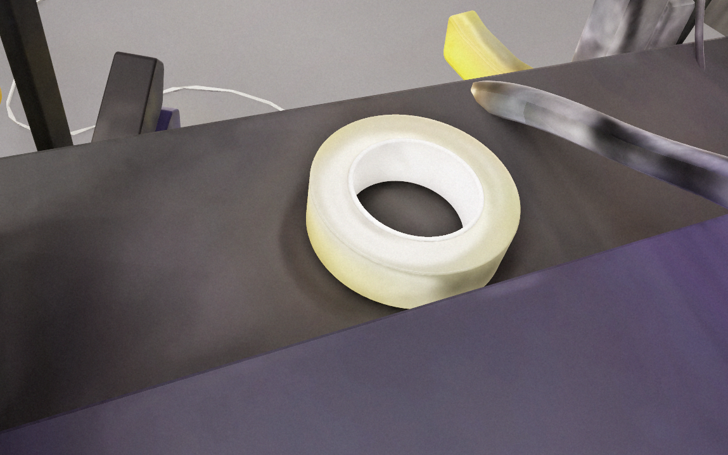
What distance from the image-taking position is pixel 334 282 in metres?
0.138

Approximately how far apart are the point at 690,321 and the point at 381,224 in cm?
6.2

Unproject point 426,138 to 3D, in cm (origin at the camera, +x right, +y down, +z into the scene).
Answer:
(1.4, -2.0, 14.8)

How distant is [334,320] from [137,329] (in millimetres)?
38

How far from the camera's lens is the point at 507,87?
0.173 metres

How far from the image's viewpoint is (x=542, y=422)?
0.107m

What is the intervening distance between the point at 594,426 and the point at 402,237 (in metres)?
0.049

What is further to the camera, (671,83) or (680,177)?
(671,83)

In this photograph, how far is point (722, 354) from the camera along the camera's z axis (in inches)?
4.73

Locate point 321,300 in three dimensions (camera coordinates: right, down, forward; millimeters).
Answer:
(-9, 15, 135)

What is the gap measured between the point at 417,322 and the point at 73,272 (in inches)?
2.75

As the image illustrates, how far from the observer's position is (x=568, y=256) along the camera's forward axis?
15.2 cm

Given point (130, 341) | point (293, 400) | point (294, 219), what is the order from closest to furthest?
point (293, 400) < point (130, 341) < point (294, 219)

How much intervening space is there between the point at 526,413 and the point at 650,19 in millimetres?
154

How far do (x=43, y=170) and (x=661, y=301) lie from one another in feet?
0.435

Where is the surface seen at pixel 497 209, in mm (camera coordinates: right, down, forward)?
(28, -4, 138)

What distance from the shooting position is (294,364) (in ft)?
0.348

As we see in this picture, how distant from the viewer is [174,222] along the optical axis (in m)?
0.141

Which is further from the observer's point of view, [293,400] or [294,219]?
[294,219]

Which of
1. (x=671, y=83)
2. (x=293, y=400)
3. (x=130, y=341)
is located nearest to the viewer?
(x=293, y=400)

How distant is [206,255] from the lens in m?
0.137

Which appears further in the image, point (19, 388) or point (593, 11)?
point (593, 11)

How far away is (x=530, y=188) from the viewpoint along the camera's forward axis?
16.3 centimetres
